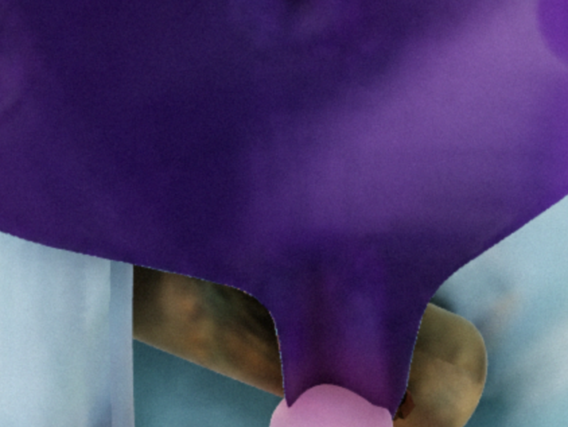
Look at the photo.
Query: does the camera sit more than 0.1 meters from the purple rake at pixel (255, 142)
Result: nope
Query: the depth at the spot at pixel (290, 315) in meters?
Result: 0.064
Query: which is nearer, the spot at pixel (557, 255) or the spot at pixel (487, 170)
Result: spot at pixel (487, 170)
